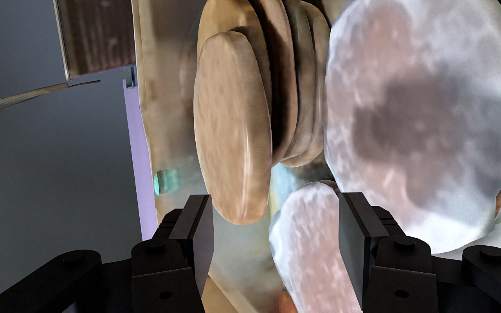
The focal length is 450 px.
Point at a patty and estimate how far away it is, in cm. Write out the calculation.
Position in the image: (235, 157)
Opposite edges: (223, 31), (241, 225)
Span in the image = sqrt((241 - 223)^2 + (225 - 31)^2) = 195 px
Real span: about 9.3 cm
Distance = focal length * real span / span in the image = 450 * 9.3 / 195 = 21.5 cm
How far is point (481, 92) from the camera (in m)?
0.141
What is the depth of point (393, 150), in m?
0.184
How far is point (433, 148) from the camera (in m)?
0.163
